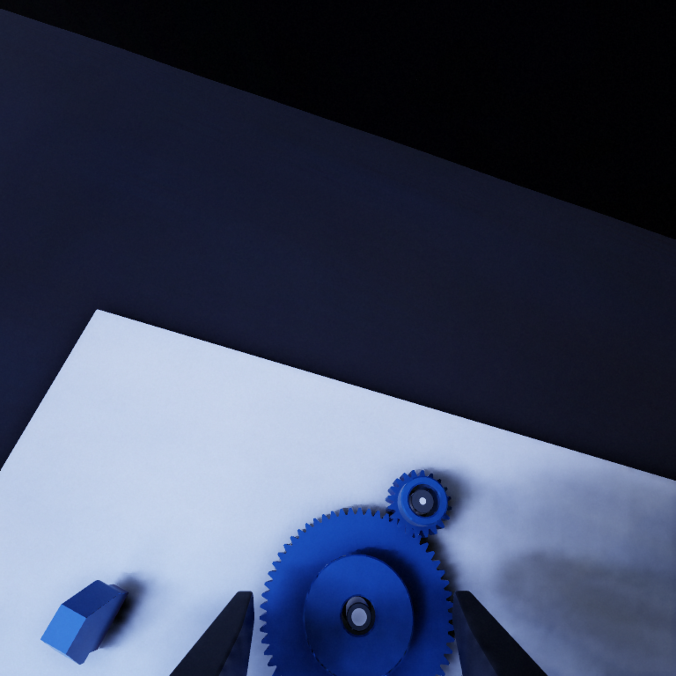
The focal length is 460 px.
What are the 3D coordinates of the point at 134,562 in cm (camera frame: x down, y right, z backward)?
(7.9, -7.2, -16.2)

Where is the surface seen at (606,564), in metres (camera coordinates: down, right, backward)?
(0.079, 0.094, -0.162)

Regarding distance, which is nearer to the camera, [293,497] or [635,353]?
[293,497]

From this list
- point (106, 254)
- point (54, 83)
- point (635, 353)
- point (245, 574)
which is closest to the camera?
point (245, 574)

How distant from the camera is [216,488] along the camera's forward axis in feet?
0.57

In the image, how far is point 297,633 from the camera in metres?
0.14

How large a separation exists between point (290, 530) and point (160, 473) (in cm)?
5.4

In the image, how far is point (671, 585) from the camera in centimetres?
15.9

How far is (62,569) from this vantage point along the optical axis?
0.16 meters

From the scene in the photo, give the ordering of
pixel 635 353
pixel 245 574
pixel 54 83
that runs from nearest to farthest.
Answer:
pixel 245 574 < pixel 635 353 < pixel 54 83

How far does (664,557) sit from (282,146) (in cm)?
24.9

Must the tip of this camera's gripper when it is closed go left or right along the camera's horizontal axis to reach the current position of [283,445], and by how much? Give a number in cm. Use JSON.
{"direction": "left", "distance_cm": 2.5}

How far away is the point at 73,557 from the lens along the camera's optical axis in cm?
16.3

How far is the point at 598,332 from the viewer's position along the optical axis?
20.6cm

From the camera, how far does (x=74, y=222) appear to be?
0.23 m

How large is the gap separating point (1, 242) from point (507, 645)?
0.868ft

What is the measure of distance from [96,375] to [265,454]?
0.08 meters

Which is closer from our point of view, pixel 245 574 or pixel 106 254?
pixel 245 574

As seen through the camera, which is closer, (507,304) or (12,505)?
(12,505)

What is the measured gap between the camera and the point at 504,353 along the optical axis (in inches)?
7.93

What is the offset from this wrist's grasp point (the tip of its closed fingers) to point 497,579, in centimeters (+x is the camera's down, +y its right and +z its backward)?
(0.9, 5.1, -3.2)

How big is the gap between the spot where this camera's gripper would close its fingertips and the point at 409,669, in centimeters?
3.5

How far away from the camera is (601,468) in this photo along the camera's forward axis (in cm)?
17.5

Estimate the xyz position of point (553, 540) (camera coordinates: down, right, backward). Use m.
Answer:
(0.072, 0.077, -0.165)

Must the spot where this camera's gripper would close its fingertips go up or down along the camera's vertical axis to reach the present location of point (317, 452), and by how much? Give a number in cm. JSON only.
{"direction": "up", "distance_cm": 3.0}

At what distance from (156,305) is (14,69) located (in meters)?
0.20

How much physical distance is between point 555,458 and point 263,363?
4.76 inches
